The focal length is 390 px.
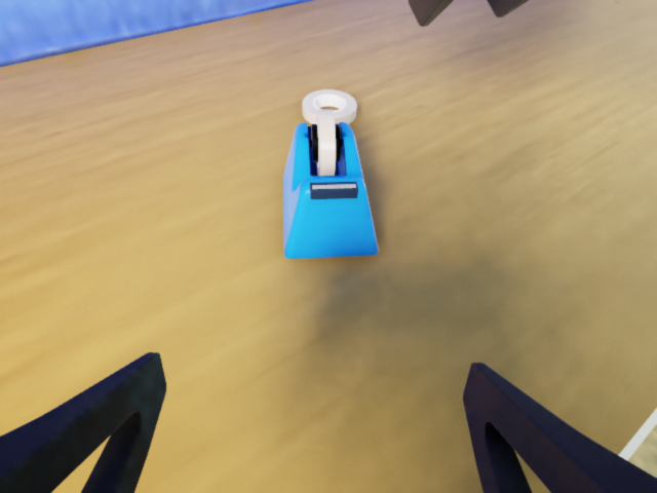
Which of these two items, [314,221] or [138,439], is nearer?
[138,439]

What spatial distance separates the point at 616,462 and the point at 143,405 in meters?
0.099

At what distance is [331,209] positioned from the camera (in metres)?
0.220

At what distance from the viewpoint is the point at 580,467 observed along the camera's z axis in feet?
0.205

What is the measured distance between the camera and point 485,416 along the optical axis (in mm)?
95

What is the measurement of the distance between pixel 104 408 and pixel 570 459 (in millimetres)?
87

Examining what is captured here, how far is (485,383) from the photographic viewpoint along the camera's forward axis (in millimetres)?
96

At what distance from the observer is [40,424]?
0.069m

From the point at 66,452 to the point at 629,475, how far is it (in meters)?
0.094

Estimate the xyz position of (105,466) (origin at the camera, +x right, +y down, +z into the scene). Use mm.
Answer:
(-51, 50, 88)

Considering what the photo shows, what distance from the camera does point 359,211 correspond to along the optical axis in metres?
0.222

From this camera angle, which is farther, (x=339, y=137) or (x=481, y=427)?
(x=339, y=137)

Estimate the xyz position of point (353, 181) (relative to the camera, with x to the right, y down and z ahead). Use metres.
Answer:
(0.014, -0.036, 0.216)

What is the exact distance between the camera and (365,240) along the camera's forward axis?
0.775 feet

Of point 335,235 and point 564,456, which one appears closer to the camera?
point 564,456

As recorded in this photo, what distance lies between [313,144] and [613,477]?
0.220 meters

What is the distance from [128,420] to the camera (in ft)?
0.310
